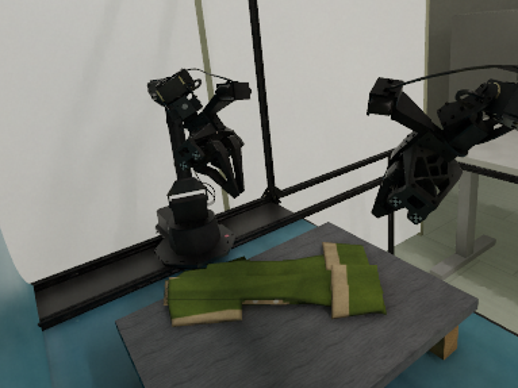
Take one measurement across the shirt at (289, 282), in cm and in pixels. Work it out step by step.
Physical size: about 38.7 cm
Edges: (165, 288), (378, 278)
Apparent size = sqrt((378 - 165)^2 + (288 - 278)^2) = 213 px
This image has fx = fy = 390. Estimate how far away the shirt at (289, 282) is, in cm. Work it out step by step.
Depth = focal length * physical size / apparent size = 390 * 38.7 / 213 = 70.9 cm
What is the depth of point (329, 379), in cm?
53.1
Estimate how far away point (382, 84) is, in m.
0.478
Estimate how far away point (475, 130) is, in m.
0.441
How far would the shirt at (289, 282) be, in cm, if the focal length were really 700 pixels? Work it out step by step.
Depth = focal length * physical size / apparent size = 700 * 38.7 / 213 = 127.2 cm
